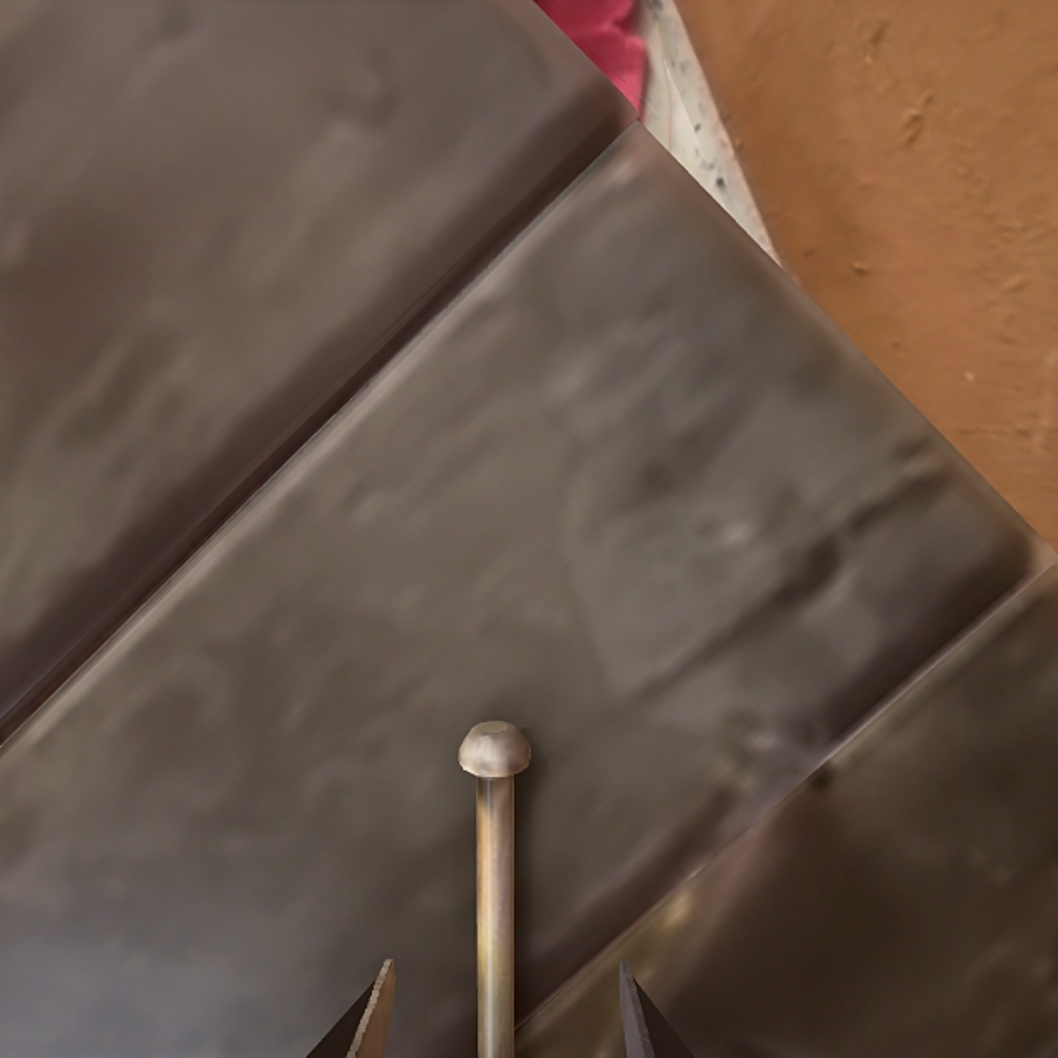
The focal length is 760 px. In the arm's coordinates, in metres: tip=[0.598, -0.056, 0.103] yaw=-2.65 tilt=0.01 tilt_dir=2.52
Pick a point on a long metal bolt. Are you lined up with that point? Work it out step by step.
Long metal bolt: pixel (500, 741)
Where the gripper would land: (509, 916)
Gap right in the image: about -0.001 m
Gap up in the image: about 0.026 m
Image right, in the arm's axes = (cos(yaw), sin(yaw)) = (cos(-2.65), sin(-2.65)) = (-0.882, -0.472)
Image up, in the arm's axes = (-sin(yaw), cos(yaw)) = (0.472, -0.882)
Move = gap right * image right + gap up * image up = -0.001 * (-0.882, -0.472) + 0.026 * (0.472, -0.882) = (0.013, -0.022) m
New position = tip + move = (0.598, -0.056) + (0.013, -0.022) = (0.611, -0.078) m
Length of the move = sqrt(0.013^2 + (-0.022)^2) = 0.026 m
Lined up (within 0.02 m)? 0.026 >= 0.02, so no
